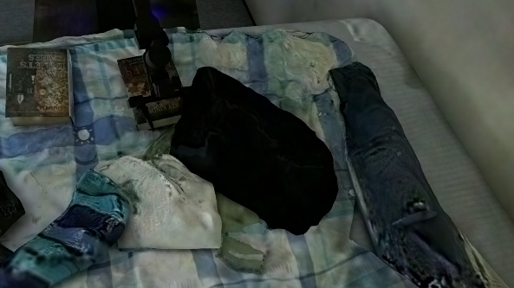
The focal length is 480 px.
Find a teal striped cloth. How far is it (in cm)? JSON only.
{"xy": [30, 264], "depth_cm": 99.7}
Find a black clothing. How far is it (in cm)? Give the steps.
Position in the image: (273, 159)
Endpoints: (184, 105), (332, 206)
Span in the image = sqrt((332 - 184)^2 + (206 - 105)^2) = 179 px
True span: about 48.0 cm
Depth = focal length * true span / span in the image = 480 * 48.0 / 179 = 128.7 cm
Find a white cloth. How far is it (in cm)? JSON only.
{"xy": [165, 218], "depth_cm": 113.0}
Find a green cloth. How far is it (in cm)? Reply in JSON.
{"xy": [242, 214], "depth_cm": 123.6}
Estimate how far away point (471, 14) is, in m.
1.397
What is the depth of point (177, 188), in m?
1.157
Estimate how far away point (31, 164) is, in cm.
121.4
